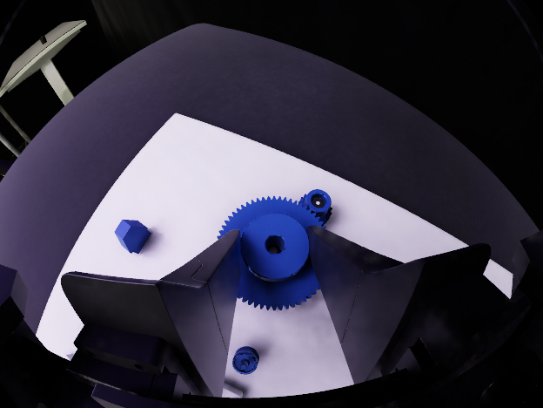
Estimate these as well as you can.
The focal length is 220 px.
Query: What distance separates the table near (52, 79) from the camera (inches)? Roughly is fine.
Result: Estimated at 24 inches.
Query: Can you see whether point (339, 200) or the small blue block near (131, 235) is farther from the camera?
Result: Point (339, 200) lies farther out.
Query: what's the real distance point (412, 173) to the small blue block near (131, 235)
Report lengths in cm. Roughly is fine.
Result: 23 centimetres
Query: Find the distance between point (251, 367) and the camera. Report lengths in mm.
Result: I'd estimate 96 millimetres.
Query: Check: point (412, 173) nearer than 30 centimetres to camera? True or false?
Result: True.
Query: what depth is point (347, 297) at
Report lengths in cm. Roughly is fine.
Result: Estimated at 7 centimetres.
